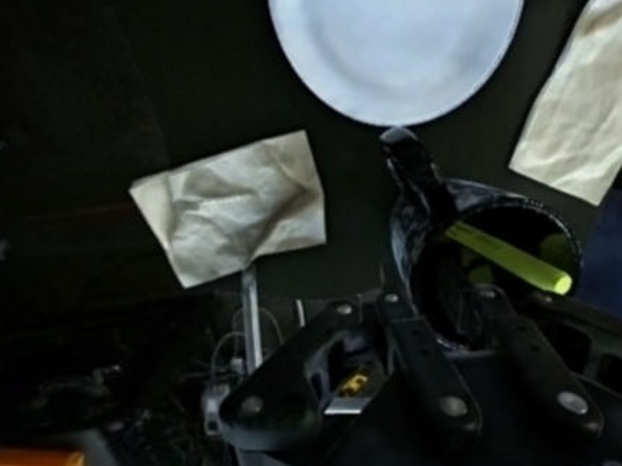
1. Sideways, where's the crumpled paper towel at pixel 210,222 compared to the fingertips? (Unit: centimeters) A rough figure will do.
The horizontal offset in the image from the tool tip to the crumpled paper towel at pixel 210,222 is 16 cm to the left.
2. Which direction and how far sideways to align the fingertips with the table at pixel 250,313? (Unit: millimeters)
The off-center distance of the table at pixel 250,313 from the gripper centerline is 121 mm to the left.
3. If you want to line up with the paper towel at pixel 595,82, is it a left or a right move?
Aligning the TCP with the paper towel at pixel 595,82 requires a shift to the right.
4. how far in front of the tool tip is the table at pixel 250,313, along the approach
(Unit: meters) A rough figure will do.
Depth-wise, along the approach, the table at pixel 250,313 lies in front of the fingers by 0.10 m.
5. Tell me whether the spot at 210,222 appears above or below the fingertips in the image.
In the image, the spot at 210,222 is above the fingertips.
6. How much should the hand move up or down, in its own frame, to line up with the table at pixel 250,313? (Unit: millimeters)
The gripper's vertical error to the table at pixel 250,313, expressed in its own frame, is 81 mm down.
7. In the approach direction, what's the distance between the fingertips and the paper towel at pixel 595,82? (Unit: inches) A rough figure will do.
Along the tool axis, the paper towel at pixel 595,82 sits beyond the tool tip by 6 in.
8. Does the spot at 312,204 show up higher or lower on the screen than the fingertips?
In the image, the spot at 312,204 appears higher than the fingertips.
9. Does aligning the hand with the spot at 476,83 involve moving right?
Yes
